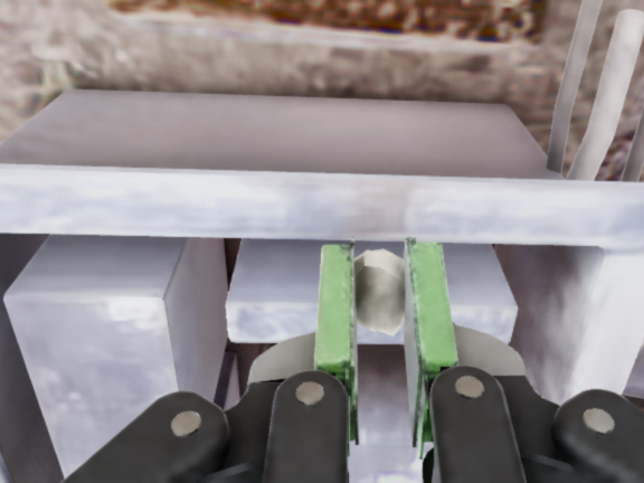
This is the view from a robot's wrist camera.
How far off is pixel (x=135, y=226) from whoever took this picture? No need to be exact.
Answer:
17 cm
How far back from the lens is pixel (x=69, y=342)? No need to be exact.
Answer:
19 cm
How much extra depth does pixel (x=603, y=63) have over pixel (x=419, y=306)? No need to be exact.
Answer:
14 cm
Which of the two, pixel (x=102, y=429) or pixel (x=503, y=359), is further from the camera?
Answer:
pixel (x=102, y=429)
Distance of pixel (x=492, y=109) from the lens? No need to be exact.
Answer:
27 cm
